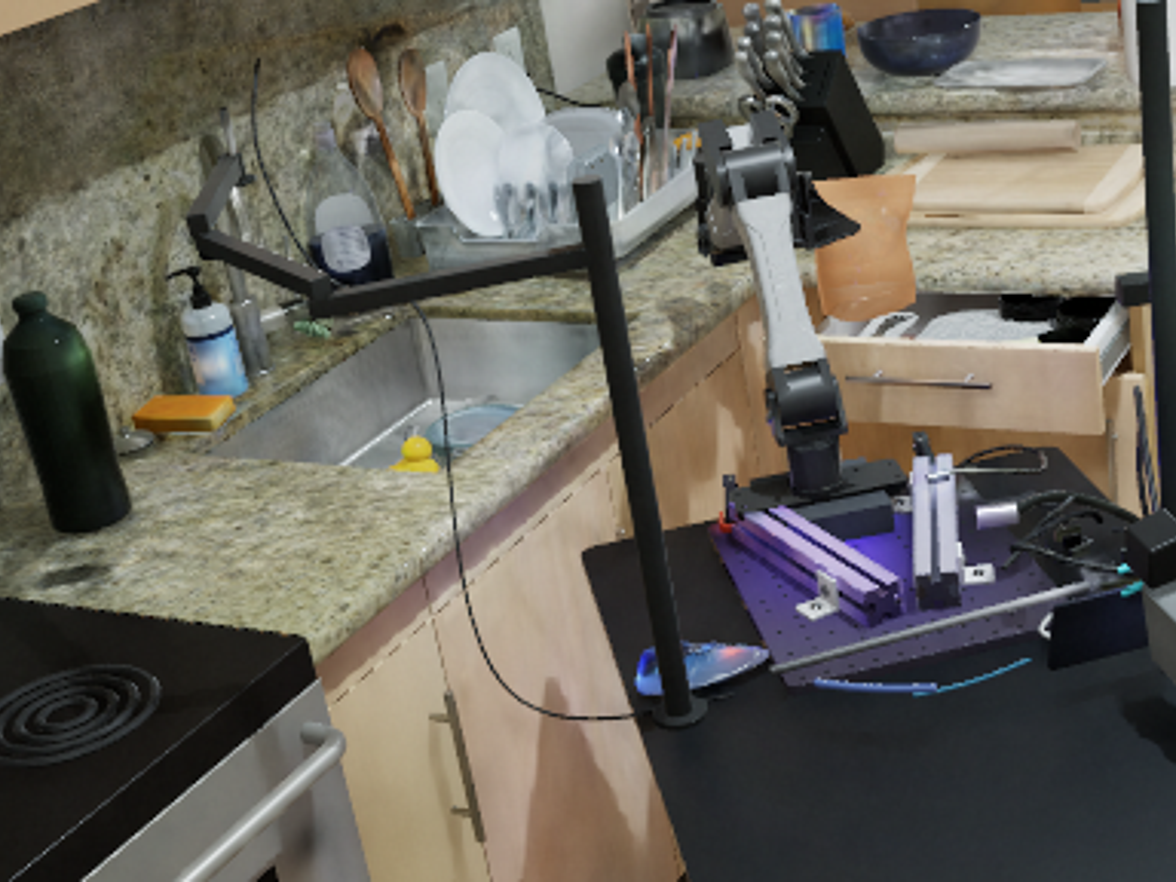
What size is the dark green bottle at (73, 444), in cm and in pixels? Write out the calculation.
Physical size ≈ 26.4 cm
Opposite edges: (31, 312), (100, 529)
Size in pixels = sqrt((100 - 31)^2 + (529 - 312)^2) = 228 px
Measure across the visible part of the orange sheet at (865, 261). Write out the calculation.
Physical size ≈ 19.1 cm
Opposite edges: (865, 178), (865, 321)
Size in pixels = 321 - 178 = 143 px
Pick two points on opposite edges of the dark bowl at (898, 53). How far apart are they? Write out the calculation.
Physical size ≈ 19.3 cm
Opposite edges: (857, 44), (976, 44)
Size in pixels = 976 - 857 = 119 px
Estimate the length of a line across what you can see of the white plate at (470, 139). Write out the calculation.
Physical size ≈ 18.9 cm
Opposite edges: (468, 110), (472, 232)
Size in pixels = sqrt((472 - 468)^2 + (232 - 110)^2) = 122 px
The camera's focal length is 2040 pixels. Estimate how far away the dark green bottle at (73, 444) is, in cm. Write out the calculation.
Distance = focal length * physical size / size in pixels = 2040 * 26.4 / 228 = 236.2 cm
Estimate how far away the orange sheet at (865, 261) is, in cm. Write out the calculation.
Distance = focal length * physical size / size in pixels = 2040 * 19.1 / 143 = 272.5 cm
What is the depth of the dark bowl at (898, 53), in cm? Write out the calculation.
Distance = focal length * physical size / size in pixels = 2040 * 19.3 / 119 = 330.9 cm
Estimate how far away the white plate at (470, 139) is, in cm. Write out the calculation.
Distance = focal length * physical size / size in pixels = 2040 * 18.9 / 122 = 316.0 cm
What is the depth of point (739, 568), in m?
2.279
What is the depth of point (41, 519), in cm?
243.2
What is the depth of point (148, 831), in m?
1.827
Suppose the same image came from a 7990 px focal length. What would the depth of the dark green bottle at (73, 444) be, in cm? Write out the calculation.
Distance = focal length * physical size / size in pixels = 7990 * 26.4 / 228 = 925.2 cm
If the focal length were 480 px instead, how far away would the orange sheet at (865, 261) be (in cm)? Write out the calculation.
Distance = focal length * physical size / size in pixels = 480 * 19.1 / 143 = 64.1 cm
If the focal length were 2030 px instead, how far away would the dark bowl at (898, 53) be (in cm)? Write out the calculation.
Distance = focal length * physical size / size in pixels = 2030 * 19.3 / 119 = 329.2 cm
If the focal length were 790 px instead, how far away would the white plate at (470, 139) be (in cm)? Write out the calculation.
Distance = focal length * physical size / size in pixels = 790 * 18.9 / 122 = 122.4 cm
